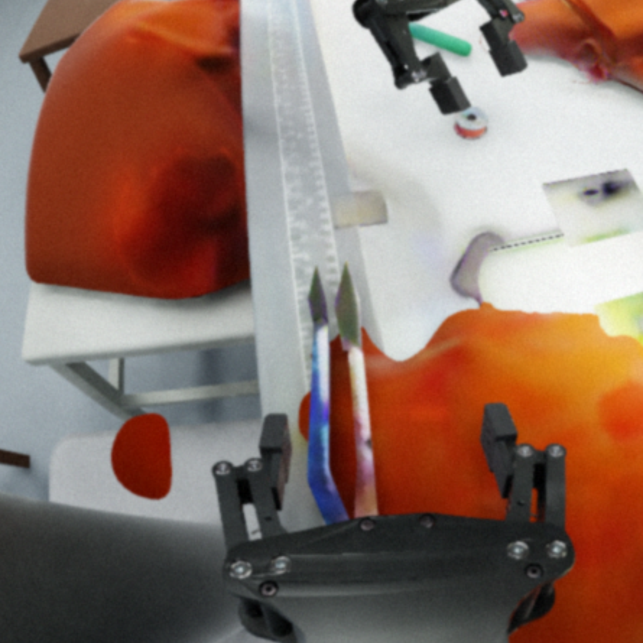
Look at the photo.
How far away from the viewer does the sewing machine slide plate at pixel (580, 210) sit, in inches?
10.0

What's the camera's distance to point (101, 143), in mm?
600

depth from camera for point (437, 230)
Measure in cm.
26.3

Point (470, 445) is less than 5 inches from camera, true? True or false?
False

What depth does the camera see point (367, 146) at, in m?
0.292

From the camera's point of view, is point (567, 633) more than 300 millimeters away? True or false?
False

